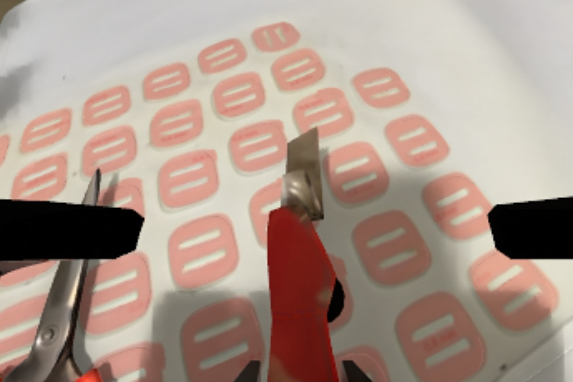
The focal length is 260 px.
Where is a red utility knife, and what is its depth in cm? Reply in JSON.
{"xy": [311, 288], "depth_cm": 9.6}
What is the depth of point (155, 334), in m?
0.145
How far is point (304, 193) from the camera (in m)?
0.116
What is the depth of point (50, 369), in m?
0.130
